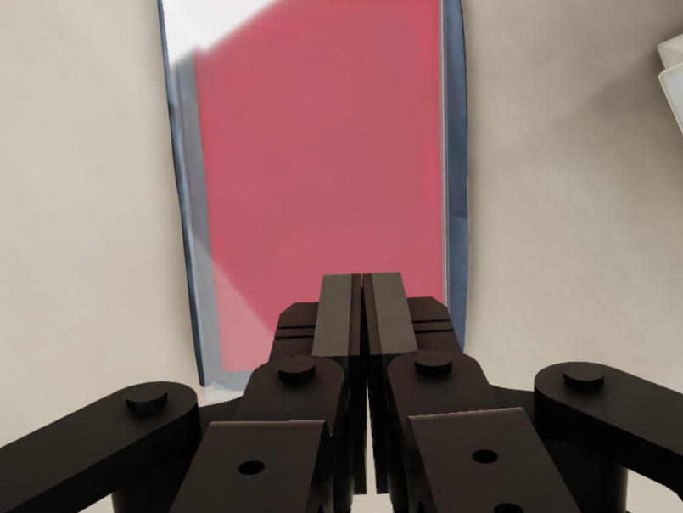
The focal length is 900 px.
What distance is the point at <385, 406> from the camera at? No need to be exact. Say it as you would aloud.
Five inches.
What distance is the point at <649, 388> from the camera at? No need to be exact. Say it as you would aloud.
Four inches.
What distance is the point at <268, 369> from the camera at? No need to be exact. Say it as you would aloud.
Five inches.
What distance is the point at <461, 42> from the camera at? No need to be exact. Say it as you would aloud.
Ten inches.
What distance is the point at <471, 386> from the camera at? No need to be exact. Say it as you would aloud.
Four inches.
